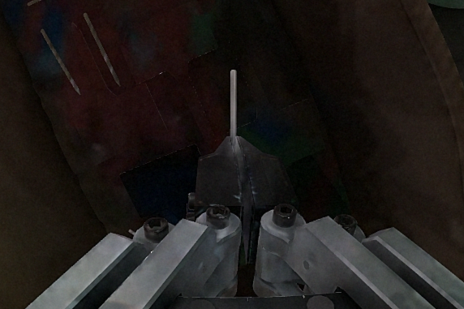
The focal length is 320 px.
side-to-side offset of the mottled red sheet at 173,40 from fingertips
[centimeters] 3.6 left
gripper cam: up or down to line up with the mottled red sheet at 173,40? up
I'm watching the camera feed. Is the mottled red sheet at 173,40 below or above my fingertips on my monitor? above
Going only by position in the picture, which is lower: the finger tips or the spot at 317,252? the spot at 317,252
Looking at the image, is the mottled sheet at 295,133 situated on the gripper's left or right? right
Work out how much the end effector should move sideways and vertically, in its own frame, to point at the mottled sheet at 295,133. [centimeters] 5.0 right; 2.8 down
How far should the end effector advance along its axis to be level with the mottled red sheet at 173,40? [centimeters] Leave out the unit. 9.5
